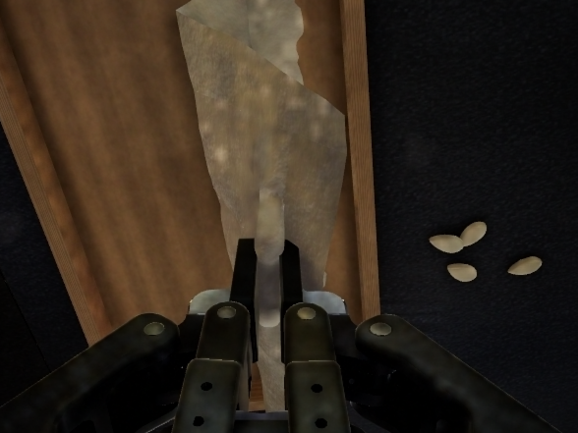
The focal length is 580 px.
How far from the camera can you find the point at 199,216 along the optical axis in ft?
0.97

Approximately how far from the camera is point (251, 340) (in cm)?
16.5

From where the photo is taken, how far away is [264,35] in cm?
25.0

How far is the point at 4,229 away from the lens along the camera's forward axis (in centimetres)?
30.5

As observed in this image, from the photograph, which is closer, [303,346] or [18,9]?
[303,346]

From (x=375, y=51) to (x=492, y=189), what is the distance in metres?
0.10

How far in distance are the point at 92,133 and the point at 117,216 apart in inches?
1.81

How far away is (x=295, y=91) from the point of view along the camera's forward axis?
0.540ft

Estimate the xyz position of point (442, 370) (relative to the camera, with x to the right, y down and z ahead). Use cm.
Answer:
(3.5, 3.5, 13.2)

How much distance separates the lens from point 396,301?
33.9 centimetres

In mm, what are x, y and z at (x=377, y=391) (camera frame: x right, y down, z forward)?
(23, 45, 149)

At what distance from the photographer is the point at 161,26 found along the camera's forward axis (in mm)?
248

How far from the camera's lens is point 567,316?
1.144 feet

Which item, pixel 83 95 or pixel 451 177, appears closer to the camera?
pixel 83 95

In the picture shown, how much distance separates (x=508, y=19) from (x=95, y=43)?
0.602ft

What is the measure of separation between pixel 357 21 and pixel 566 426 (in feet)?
1.06

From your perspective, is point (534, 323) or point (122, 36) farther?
point (534, 323)
